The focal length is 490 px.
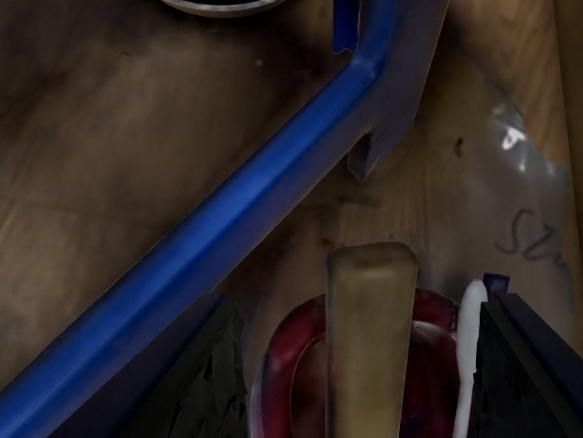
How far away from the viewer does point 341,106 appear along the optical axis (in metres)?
0.143

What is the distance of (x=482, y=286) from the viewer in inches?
4.74

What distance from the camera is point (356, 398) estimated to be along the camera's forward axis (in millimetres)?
121

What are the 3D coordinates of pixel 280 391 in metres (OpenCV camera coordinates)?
(-0.002, 0.044, 0.124)

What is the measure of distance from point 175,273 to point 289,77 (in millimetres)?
154

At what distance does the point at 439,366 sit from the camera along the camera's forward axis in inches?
7.66

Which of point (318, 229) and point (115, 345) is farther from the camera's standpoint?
point (318, 229)

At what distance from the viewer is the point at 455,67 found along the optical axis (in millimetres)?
256

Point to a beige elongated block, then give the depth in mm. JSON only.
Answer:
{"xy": [361, 300], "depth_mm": 108}

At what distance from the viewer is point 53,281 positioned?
0.214m

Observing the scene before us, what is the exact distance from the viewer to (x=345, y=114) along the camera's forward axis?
14.4 centimetres

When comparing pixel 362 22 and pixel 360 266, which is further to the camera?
pixel 362 22

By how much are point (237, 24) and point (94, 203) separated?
0.115 m

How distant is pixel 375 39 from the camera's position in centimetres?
13.6

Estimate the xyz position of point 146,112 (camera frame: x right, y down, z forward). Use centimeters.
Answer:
(-6.5, -4.9, 24.4)

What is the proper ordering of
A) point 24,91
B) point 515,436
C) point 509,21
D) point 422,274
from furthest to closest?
1. point 509,21
2. point 24,91
3. point 422,274
4. point 515,436
